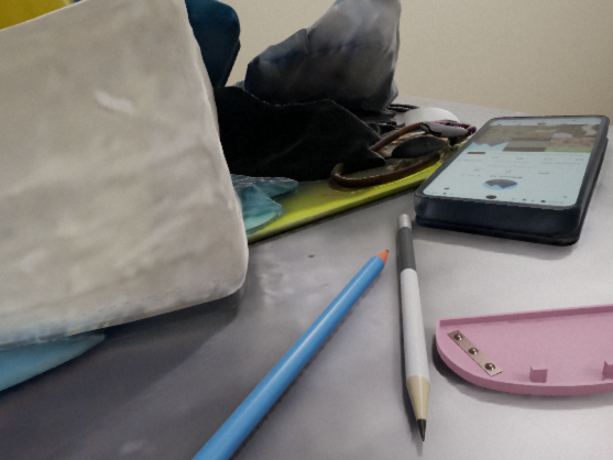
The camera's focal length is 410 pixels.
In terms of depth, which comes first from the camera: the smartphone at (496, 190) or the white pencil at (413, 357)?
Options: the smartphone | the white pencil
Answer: the white pencil
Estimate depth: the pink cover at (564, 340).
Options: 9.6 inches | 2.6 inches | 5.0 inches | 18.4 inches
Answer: 5.0 inches
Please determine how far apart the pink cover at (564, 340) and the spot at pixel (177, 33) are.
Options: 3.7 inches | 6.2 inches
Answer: 6.2 inches
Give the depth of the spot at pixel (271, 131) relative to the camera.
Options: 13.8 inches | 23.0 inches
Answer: 13.8 inches
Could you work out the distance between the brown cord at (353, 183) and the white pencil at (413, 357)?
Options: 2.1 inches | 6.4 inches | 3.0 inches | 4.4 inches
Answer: 6.4 inches
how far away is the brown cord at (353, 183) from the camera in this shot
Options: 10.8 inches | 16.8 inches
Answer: 10.8 inches
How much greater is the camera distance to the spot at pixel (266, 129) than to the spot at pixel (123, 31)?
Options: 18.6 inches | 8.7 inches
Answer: 8.7 inches
